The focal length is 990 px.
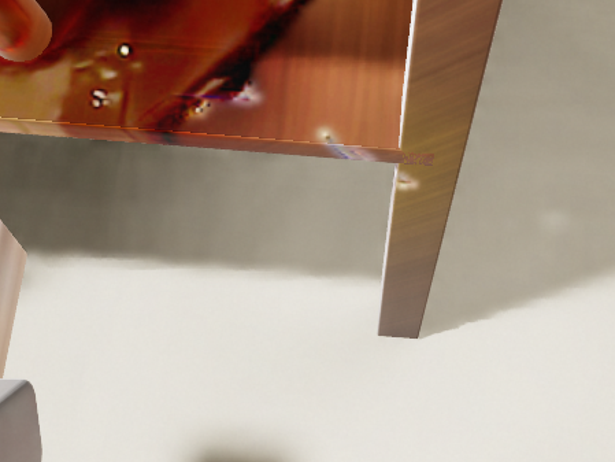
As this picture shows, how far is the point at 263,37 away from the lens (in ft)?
2.60

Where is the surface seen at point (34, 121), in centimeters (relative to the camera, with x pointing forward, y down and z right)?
(76.9, -8.0, -20.2)

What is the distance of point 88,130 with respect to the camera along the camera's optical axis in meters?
0.77

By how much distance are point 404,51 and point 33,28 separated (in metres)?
0.28

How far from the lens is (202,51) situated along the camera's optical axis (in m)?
0.79

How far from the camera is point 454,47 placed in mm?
623

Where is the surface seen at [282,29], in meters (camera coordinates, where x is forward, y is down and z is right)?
(0.794, -0.155, -0.018)

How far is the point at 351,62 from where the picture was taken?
2.560 feet

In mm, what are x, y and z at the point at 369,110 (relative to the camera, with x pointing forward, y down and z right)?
(763, -91, 48)

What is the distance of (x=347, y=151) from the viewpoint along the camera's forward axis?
76.0 cm

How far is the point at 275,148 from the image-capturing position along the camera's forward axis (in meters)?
0.77

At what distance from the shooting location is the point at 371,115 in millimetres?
761

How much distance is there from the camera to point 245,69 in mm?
780
